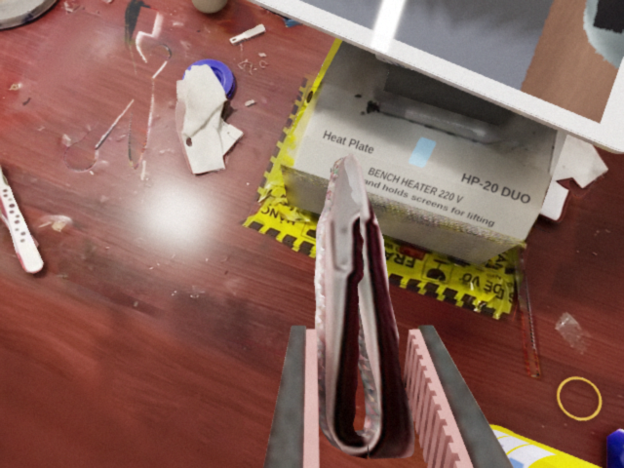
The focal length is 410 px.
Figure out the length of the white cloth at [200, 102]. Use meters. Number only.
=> 0.090
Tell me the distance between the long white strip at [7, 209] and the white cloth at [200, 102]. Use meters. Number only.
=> 0.198
